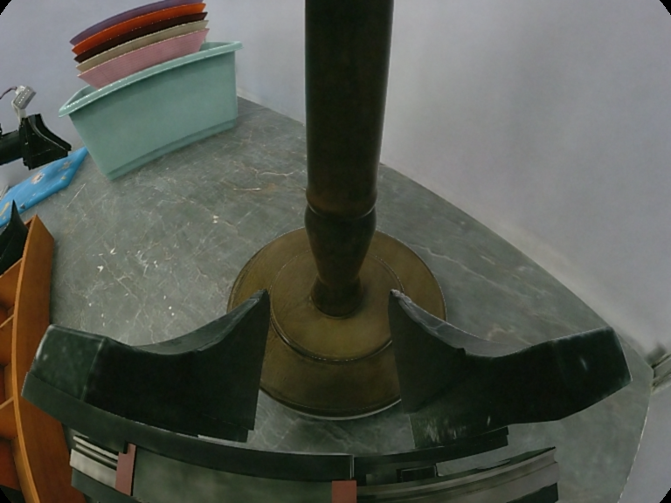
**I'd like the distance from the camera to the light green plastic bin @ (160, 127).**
~34.1 centimetres

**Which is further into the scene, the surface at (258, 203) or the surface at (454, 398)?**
the surface at (258, 203)

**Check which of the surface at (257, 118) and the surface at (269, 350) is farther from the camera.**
the surface at (257, 118)

